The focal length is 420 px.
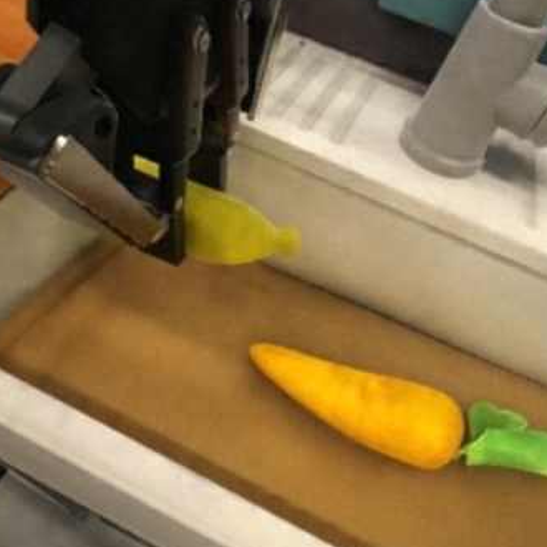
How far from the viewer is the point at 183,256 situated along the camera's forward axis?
0.608 feet

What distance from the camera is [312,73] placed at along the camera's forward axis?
10.17 inches

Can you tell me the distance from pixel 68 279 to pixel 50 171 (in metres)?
0.173

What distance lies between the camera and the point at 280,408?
21.9 cm

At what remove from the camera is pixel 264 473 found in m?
0.200

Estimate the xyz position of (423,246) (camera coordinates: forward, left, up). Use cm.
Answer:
(22.5, -8.3, 1.6)

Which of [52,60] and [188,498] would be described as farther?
[188,498]

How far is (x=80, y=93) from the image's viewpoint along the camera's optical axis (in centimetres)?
9.1

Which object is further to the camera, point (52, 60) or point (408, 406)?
point (408, 406)

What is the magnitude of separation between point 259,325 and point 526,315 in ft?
0.503

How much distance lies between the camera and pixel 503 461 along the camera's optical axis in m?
0.189

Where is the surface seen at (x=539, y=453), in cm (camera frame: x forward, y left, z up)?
(19.0, -12.2, -8.1)

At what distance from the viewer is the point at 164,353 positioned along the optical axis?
0.756 ft

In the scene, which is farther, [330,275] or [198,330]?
[330,275]

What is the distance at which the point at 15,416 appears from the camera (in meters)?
0.133

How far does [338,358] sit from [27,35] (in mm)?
250

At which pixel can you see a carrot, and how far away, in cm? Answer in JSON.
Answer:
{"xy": [423, 433], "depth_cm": 18.4}

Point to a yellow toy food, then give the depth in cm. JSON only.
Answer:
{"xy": [216, 237], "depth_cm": 17.9}

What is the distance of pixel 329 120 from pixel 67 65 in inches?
6.51
